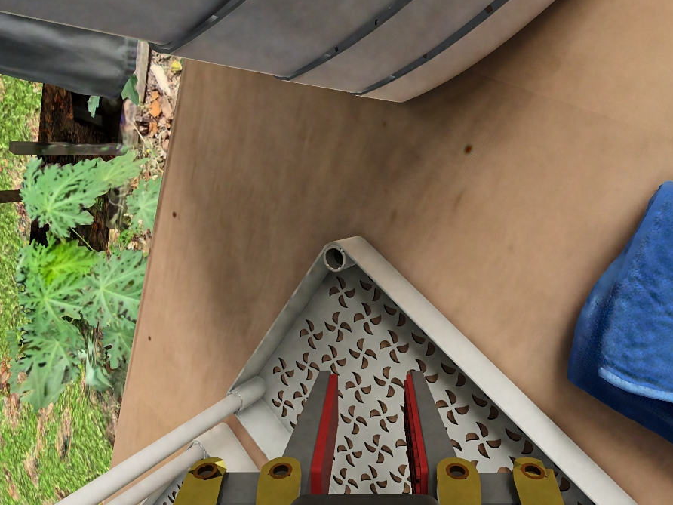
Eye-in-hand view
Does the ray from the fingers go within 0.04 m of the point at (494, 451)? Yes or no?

No.

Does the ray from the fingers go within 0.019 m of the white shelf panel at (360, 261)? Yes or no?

No.

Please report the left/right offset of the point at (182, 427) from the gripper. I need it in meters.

About 0.121 m to the left.

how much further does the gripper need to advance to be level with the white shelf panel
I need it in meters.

Roughly 0.078 m.

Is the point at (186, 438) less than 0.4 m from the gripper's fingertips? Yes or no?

Yes.

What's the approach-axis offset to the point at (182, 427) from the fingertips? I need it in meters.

Still 0.092 m.

